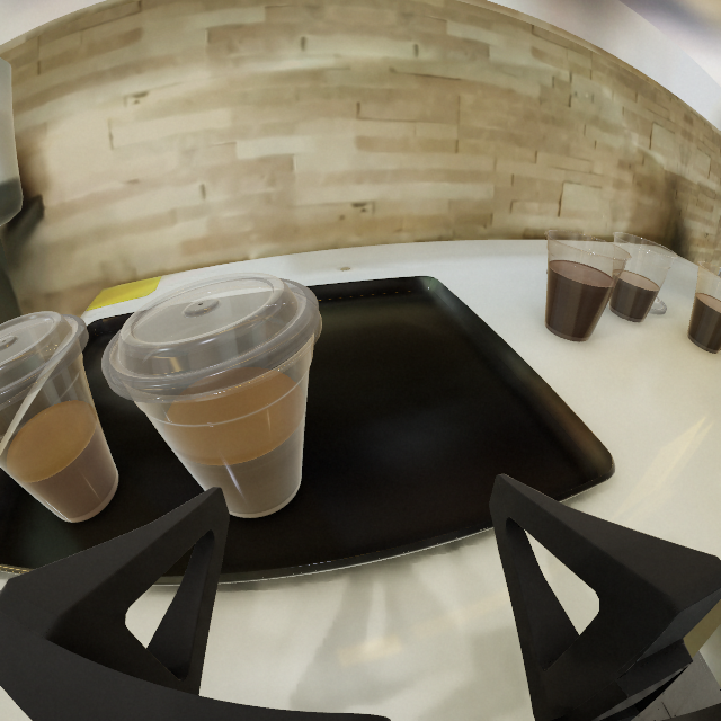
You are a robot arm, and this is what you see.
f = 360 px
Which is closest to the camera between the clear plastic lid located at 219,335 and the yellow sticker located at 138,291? The clear plastic lid is nearer.
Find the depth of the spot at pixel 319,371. Around 282 millimetres.
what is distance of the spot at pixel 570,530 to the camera It's about 63 millimetres away.
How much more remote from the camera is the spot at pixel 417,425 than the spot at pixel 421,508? Depth difference is 53 millimetres.
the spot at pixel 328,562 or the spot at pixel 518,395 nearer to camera The spot at pixel 328,562 is in front.
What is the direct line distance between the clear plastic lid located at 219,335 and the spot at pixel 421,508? About 134 millimetres.
